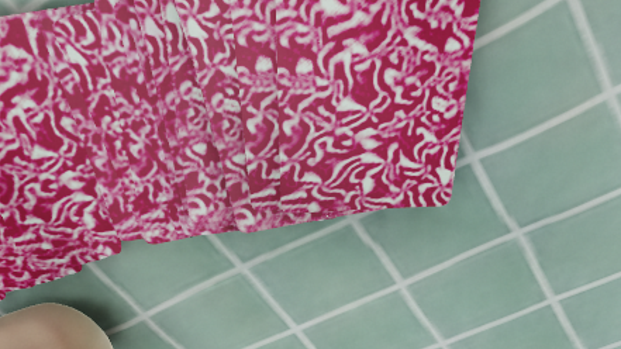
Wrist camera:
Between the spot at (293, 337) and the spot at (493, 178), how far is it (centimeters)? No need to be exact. Around 11 cm, point to point.
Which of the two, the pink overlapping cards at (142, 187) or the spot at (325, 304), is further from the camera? Looks like the spot at (325, 304).
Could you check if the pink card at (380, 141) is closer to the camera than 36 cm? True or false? true
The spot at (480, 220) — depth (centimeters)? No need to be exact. I'd estimate 24 cm.
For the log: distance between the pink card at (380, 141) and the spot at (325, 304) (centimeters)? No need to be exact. Roughly 8 cm.
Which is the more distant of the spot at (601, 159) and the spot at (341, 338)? The spot at (341, 338) is deeper.
